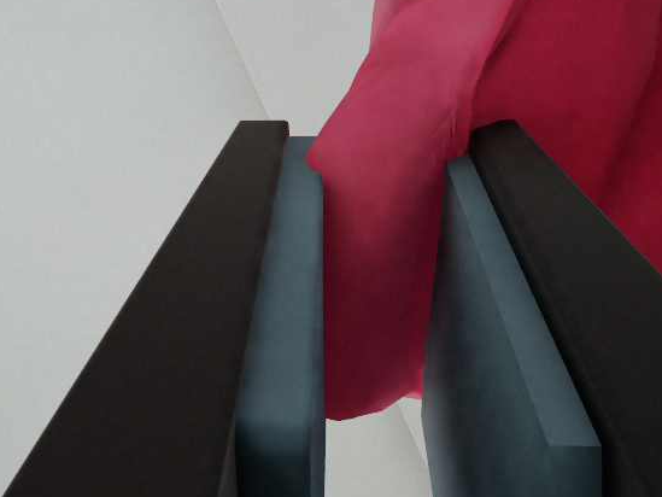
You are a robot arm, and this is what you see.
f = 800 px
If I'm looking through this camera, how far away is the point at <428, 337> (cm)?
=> That's 7.1 cm.
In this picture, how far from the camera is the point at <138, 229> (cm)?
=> Approximately 46.7 cm.
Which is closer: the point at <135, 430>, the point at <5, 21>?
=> It's the point at <135, 430>.
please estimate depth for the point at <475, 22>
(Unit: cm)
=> Depth: 5.6 cm.
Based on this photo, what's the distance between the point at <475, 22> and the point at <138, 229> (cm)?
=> It's about 42.9 cm.
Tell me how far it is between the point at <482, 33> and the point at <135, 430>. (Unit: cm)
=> approx 3.8 cm
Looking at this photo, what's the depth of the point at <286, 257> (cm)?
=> It's 4.5 cm away.
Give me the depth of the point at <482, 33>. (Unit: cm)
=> About 5.5 cm.
